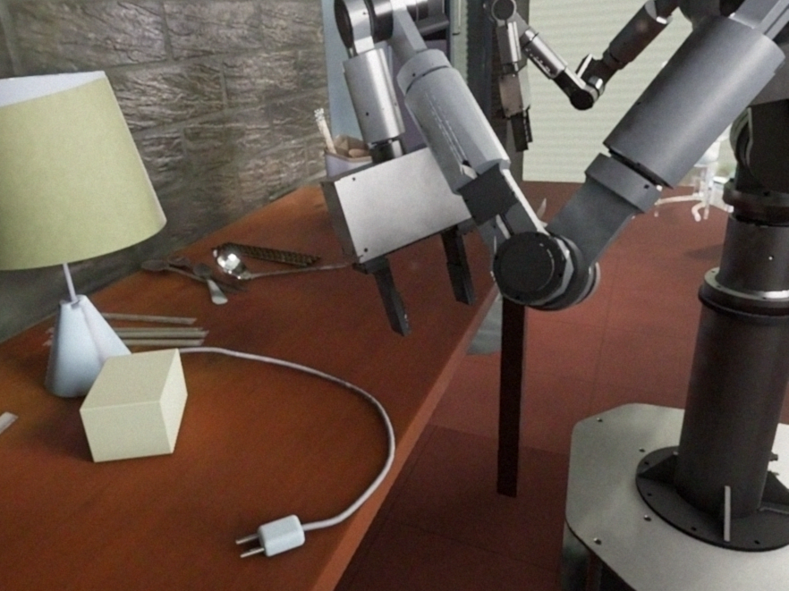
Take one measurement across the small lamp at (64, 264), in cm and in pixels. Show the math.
Real size ≈ 35.0 cm
Opposite edges: (49, 75), (76, 396)
Size in pixels = √((76 - 49)² + (396 - 75)²) = 322 px
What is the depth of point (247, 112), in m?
1.321
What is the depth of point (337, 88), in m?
1.953
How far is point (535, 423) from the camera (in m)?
1.769
